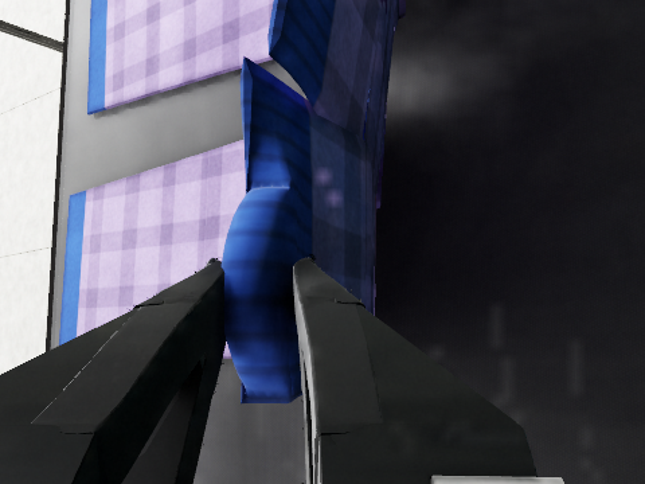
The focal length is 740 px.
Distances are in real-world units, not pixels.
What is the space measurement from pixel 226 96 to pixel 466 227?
0.202 meters

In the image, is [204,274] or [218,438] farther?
[218,438]

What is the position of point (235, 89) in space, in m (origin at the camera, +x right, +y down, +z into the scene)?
(-0.056, -0.098, 0.475)

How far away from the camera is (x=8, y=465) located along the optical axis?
84 millimetres

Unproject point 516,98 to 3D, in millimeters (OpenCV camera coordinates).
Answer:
(91, -67, 346)

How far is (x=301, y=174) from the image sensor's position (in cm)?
19.1

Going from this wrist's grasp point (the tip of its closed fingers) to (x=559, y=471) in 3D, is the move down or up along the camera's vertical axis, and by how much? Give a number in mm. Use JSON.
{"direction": "down", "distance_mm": 88}

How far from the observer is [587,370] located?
309mm

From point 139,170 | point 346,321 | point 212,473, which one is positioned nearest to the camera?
point 346,321

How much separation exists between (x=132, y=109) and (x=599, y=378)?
38.4cm

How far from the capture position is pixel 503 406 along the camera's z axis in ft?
1.087

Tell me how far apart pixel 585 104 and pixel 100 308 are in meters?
0.363

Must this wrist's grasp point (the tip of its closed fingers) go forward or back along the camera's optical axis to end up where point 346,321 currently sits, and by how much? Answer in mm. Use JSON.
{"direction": "back", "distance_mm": 40}

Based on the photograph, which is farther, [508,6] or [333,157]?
[508,6]

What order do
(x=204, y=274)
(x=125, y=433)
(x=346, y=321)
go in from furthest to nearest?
(x=204, y=274), (x=346, y=321), (x=125, y=433)

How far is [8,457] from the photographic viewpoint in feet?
0.278

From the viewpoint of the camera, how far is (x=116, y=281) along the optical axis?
1.722ft

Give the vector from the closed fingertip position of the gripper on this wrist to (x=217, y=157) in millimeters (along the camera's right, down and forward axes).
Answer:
(-55, -62, 310)

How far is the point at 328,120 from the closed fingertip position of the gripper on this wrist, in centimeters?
8.0

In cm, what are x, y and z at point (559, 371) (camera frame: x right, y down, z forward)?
(10.2, 5.6, 31.7)

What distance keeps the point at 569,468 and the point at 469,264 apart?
0.100 meters

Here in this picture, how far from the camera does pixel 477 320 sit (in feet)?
1.131

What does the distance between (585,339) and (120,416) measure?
257 millimetres

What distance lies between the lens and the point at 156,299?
0.133m

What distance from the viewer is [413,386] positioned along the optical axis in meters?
0.098

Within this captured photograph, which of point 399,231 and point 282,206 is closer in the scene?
point 282,206

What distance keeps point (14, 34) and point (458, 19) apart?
1.573 metres
